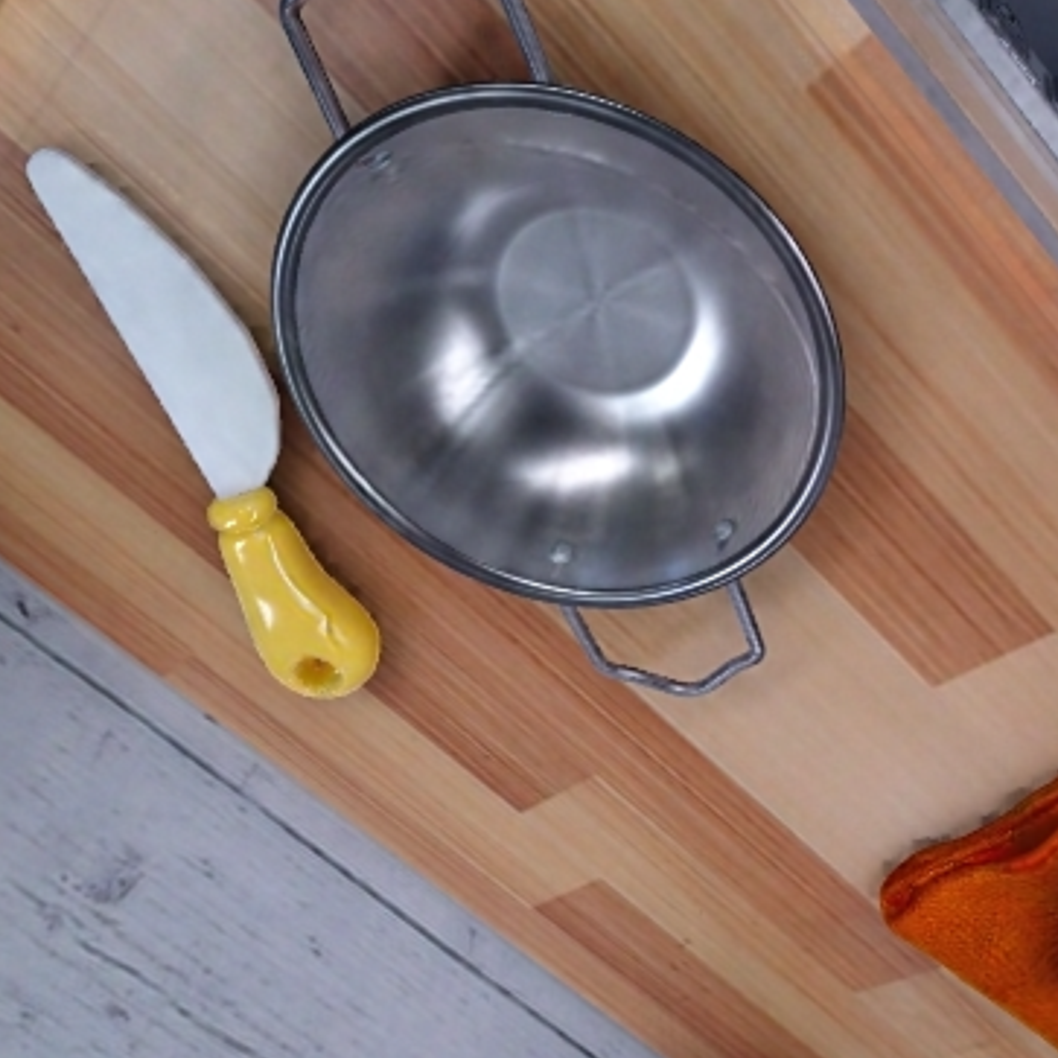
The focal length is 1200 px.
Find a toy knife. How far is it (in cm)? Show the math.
Pixel: (313, 636)
Edges: (100, 175), (350, 690)
Span in pixels = sqrt((350 - 100)^2 + (690 - 175)^2) = 572 px
Actual span ≈ 12.0 cm
Depth = focal length * actual span / span in pixels = 1200 * 12.0 / 572 = 25.2 cm
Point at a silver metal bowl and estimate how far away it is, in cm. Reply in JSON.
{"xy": [520, 322], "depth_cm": 22.5}
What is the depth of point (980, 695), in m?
0.259
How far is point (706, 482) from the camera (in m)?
0.225
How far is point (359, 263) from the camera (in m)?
0.209
